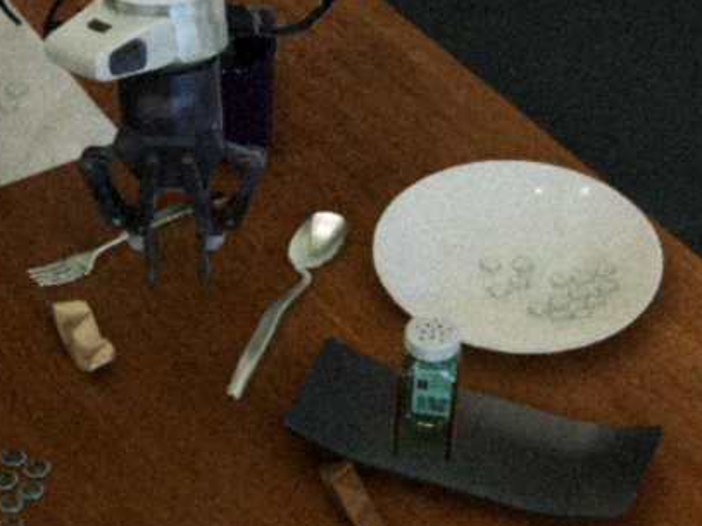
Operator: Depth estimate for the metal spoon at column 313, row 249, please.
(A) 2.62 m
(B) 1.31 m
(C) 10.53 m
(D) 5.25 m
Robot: A
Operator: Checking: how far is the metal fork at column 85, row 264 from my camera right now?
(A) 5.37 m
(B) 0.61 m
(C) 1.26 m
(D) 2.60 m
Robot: D
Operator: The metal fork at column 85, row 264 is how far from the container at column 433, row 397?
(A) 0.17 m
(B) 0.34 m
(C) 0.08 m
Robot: B
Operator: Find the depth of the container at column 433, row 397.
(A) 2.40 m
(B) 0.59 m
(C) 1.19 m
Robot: A
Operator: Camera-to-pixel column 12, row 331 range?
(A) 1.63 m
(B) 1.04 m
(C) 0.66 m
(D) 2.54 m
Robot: D
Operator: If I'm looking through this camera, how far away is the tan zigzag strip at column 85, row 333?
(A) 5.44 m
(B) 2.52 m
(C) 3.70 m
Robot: B
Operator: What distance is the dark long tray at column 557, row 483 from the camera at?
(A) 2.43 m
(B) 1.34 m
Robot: A
